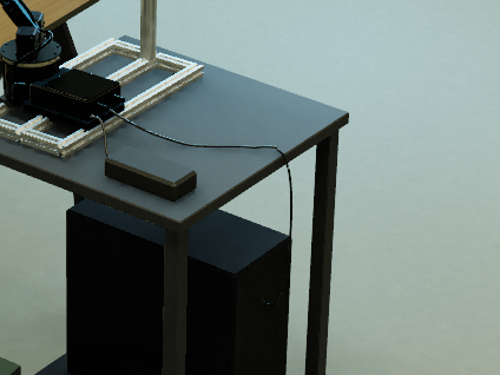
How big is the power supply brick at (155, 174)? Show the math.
Physical span: about 14.6 cm
Opposite edges: (107, 157), (193, 189)
Span in the image = sqrt((193 - 107)^2 + (189 - 157)^2) = 92 px
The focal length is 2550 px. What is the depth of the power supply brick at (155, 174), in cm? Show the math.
Distance = focal length * physical span / span in the image = 2550 * 14.6 / 92 = 404.7 cm
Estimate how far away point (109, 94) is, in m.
4.09
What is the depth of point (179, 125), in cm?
415.9
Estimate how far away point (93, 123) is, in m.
4.07
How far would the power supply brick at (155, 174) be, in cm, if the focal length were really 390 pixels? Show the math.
Distance = focal length * physical span / span in the image = 390 * 14.6 / 92 = 61.9 cm
